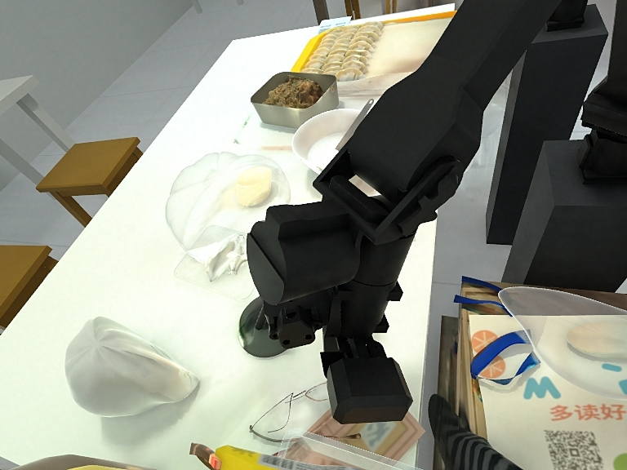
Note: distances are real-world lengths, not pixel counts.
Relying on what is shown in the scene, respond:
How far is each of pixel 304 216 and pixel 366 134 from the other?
73 mm

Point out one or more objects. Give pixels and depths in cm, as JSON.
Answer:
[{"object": "crumpled white tissue", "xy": [217, 258], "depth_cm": 55.2}, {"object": "translucent plastic bag", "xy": [137, 365], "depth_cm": 39.7}]

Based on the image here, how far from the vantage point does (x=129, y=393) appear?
1.307ft

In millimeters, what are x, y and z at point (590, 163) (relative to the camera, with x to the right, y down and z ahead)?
(384, -99, 483)

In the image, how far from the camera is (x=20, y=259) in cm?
121.8

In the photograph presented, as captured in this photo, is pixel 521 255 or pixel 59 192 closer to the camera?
pixel 521 255

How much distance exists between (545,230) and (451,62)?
42.9 centimetres

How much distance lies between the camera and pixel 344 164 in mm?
266

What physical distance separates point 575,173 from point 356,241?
1.517 feet

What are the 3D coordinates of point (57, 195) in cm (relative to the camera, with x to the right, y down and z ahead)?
(-114.5, -17.7, 156.1)

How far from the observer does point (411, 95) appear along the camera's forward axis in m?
0.225

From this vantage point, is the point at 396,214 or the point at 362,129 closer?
the point at 396,214

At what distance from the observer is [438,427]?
1.663 feet

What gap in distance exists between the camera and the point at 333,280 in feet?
0.780

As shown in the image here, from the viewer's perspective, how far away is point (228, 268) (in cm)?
55.3

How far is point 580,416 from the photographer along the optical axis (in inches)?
17.11

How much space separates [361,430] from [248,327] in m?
0.195

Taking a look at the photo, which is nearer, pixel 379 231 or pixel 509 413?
pixel 379 231
